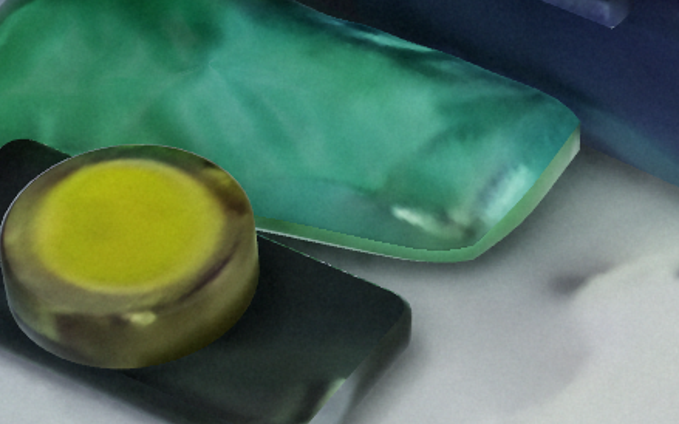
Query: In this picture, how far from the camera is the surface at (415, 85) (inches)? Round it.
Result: 43
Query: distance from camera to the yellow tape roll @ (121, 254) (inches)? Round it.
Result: 41
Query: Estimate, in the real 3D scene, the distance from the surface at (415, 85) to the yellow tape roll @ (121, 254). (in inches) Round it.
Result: 4
